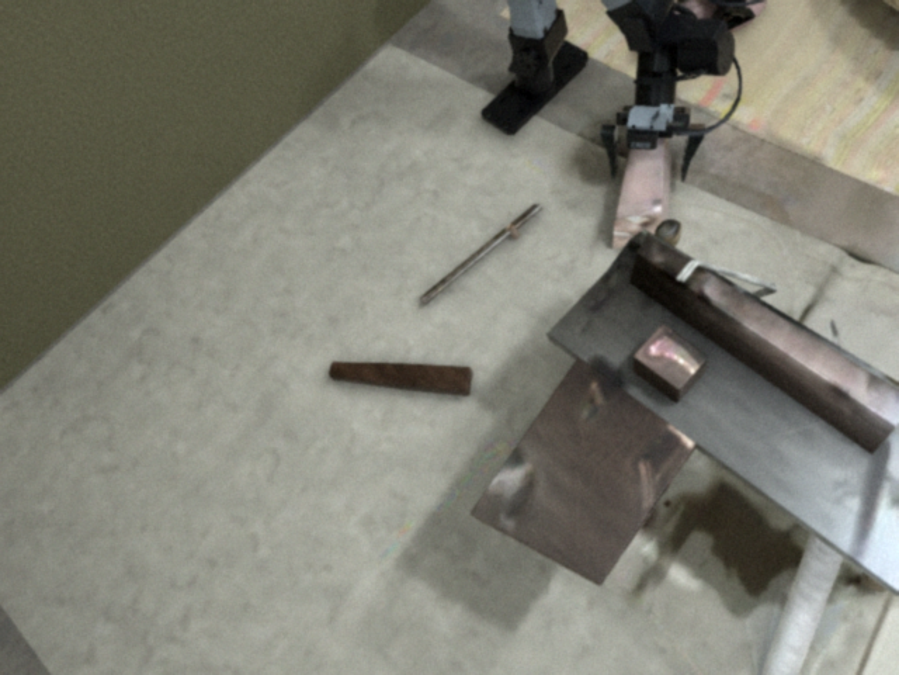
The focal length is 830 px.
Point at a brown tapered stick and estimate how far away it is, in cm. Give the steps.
Position in the image: (406, 376)
Edge pixels: (330, 368), (471, 382)
Size in the image = √((471 − 330)² + (382 − 368)²) = 142 px
Physical size ≈ 21.1 cm
Distance from the camera = focal length × physical size / size in the image = 830 × 21.1 / 142 = 123.3 cm
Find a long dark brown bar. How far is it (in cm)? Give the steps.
Position in the image: (763, 333)
Edge pixels: (639, 250), (894, 429)
Size in the image = √((894 − 639)² + (429 − 250)²) = 312 px
Physical size ≈ 30.2 cm
Distance from the camera = focal length × physical size / size in the image = 830 × 30.2 / 312 = 80.3 cm
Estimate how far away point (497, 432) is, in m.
1.151
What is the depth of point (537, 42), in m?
1.231
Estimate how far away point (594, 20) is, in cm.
143.2
